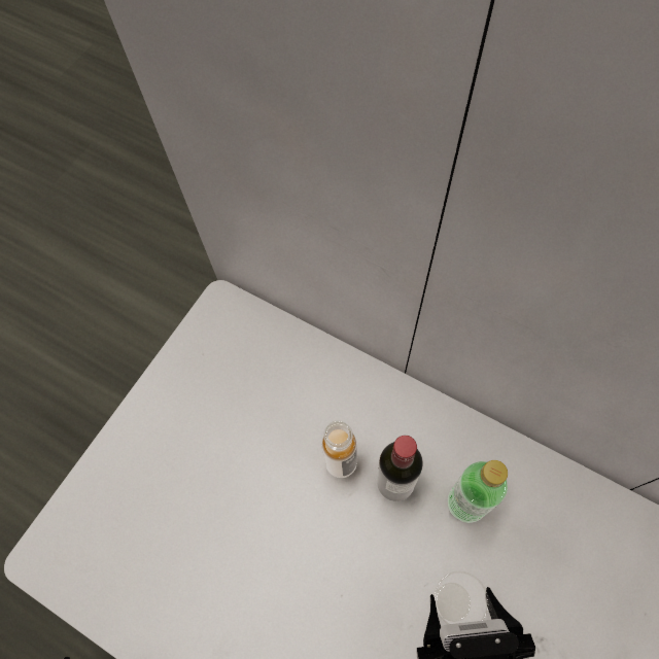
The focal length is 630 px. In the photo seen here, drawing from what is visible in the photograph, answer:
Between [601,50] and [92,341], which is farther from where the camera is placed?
[92,341]

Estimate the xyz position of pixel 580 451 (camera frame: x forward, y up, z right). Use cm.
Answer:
(97.8, -18.8, 38.7)

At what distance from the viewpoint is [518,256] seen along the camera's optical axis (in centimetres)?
64.3

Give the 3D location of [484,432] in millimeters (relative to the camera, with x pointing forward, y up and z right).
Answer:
(1039, -170, 254)

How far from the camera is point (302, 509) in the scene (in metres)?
1.001

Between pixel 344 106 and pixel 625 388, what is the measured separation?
0.464 m

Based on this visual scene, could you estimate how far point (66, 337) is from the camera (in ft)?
6.499

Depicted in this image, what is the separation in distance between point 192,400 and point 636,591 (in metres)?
0.752

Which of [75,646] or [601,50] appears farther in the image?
[75,646]

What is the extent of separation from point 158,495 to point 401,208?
63.0 centimetres

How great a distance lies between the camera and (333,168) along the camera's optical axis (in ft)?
2.257

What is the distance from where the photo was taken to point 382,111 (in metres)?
0.570

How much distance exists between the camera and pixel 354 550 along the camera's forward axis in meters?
0.972

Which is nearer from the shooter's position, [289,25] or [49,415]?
[289,25]

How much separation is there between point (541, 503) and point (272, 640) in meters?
0.457

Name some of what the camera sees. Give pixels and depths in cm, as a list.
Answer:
- green soda bottle (471,490): 82.1 cm
- dark wine bottle (393,461): 84.1 cm
- orange juice bottle (341,461): 91.0 cm

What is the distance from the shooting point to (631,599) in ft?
3.042

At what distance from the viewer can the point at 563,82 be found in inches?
17.51
